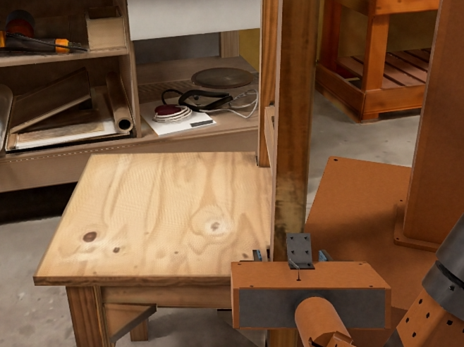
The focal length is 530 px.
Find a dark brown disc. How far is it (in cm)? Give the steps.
Pixel: (203, 79)
Edges: (191, 78), (253, 78)
Span in the image = 253 - 191 = 62 px
True span ≈ 24.8 cm
Depth = focal length * true span / span in the image = 530 * 24.8 / 62 = 212.0 cm
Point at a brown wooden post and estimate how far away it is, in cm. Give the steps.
Pixel: (292, 155)
Edges: (276, 63), (315, 65)
Span in the image = sqrt((315 - 276)^2 + (65 - 63)^2) = 39 px
True span ≈ 4.9 cm
Depth = focal length * true span / span in the image = 530 * 4.9 / 39 = 66.6 cm
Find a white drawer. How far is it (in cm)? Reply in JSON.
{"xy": [171, 4], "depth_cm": 149.0}
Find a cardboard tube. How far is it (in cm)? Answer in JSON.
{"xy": [117, 94], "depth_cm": 179.5}
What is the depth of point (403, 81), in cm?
231.3
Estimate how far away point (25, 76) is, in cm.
201.2
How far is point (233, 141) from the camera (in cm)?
172.1
